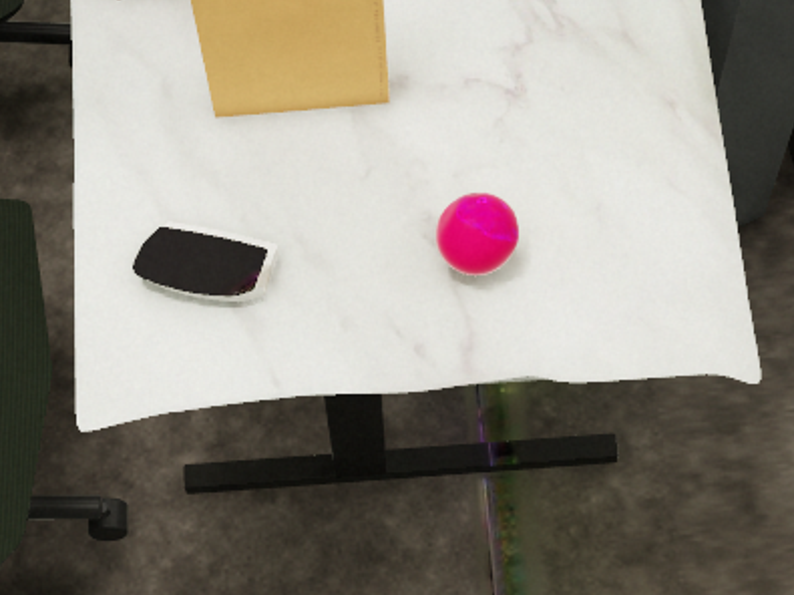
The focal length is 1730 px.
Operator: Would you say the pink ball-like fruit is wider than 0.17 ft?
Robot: yes
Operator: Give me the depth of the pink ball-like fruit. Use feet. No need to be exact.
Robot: 5
